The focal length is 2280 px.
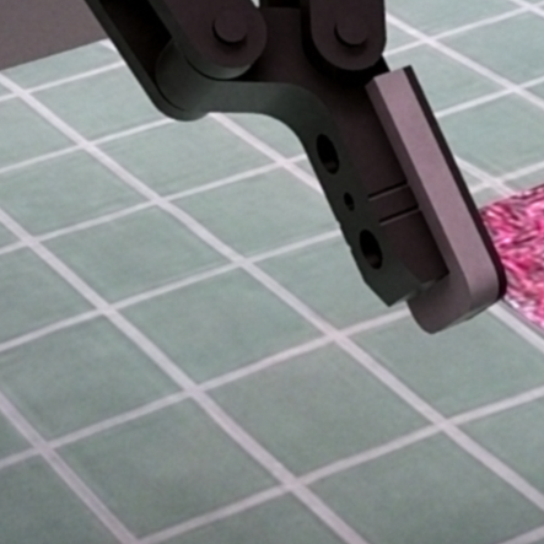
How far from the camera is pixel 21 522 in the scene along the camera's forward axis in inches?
19.18

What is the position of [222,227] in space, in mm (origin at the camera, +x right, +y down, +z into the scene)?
(-13, -12, 597)

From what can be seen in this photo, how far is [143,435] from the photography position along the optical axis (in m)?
0.513

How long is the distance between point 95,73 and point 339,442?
9.09 inches

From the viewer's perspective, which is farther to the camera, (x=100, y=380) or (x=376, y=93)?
(x=100, y=380)

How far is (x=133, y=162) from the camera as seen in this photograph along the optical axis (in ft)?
2.098

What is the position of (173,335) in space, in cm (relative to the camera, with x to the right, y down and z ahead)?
(-2.4, 1.5, 54.9)

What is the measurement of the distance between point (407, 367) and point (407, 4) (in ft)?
0.737

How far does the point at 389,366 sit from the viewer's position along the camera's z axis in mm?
529

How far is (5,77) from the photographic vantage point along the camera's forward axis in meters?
0.703

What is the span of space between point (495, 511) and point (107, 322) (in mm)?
127

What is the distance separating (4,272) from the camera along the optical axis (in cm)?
58.6

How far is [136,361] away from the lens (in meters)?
0.540

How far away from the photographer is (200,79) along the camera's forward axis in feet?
1.105

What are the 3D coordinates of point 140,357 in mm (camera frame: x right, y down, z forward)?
(-31, 20, 542)

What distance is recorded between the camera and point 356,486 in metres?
0.487

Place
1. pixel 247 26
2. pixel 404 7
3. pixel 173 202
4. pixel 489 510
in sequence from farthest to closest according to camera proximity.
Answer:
pixel 404 7, pixel 173 202, pixel 489 510, pixel 247 26

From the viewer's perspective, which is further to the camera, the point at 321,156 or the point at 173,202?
the point at 173,202

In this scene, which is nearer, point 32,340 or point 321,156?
point 321,156

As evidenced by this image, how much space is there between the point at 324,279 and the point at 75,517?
0.109 metres

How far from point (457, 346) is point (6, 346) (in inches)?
4.28

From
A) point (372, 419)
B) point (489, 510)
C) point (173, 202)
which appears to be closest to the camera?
point (489, 510)
